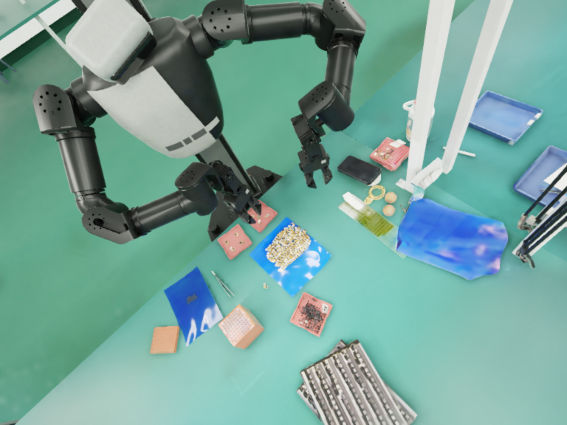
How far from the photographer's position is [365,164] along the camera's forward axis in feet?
3.625

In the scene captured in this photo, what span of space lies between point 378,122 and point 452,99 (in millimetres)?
287

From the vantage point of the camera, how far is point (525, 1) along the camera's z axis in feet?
4.365

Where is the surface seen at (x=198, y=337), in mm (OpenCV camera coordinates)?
(-275, 406, 998)

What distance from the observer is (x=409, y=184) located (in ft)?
3.339

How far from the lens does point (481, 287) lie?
861 mm

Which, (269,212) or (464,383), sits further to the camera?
(269,212)

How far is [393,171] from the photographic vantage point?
109.9 centimetres

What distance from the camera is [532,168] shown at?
964 millimetres

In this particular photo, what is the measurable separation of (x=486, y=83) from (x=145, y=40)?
1202 millimetres

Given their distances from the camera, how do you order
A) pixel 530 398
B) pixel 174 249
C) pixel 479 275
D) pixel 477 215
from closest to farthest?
pixel 530 398
pixel 479 275
pixel 477 215
pixel 174 249

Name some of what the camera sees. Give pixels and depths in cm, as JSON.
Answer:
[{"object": "green film strip", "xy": [370, 223], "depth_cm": 103.2}, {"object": "tray", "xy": [402, 151], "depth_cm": 110.0}, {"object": "blue plastic bag", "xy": [452, 232], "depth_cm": 94.1}, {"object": "empty blue bin", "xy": [498, 122], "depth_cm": 108.2}, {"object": "blue sheet", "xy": [196, 299], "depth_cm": 106.0}]

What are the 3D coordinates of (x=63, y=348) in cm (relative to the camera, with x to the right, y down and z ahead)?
(-139.7, 86.7, 195.6)

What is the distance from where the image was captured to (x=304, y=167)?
90.3 centimetres

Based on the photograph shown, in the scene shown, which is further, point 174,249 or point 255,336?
point 174,249

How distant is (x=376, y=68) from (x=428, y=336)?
87.01 inches

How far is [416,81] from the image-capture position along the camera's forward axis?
4.176 ft

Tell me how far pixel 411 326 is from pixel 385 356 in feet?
0.368
